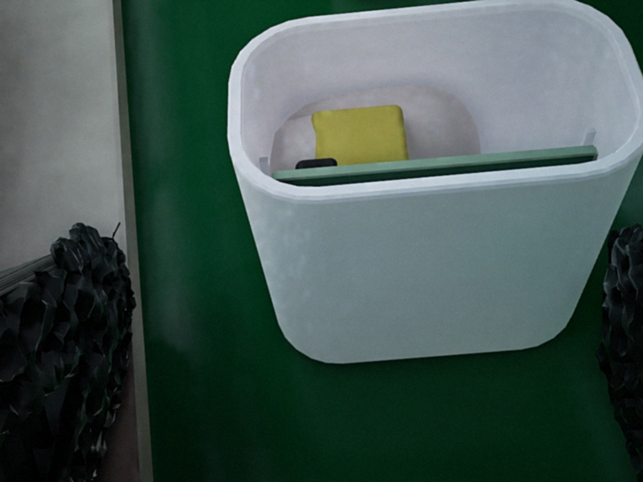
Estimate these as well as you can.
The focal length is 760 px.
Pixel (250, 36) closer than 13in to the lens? Yep.
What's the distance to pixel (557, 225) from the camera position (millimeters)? About 82mm.
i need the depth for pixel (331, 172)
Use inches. About 3.2in.
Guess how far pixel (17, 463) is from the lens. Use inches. About 3.3in.
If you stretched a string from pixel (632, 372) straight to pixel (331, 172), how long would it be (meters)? About 0.050m.
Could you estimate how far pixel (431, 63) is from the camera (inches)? About 3.7in.
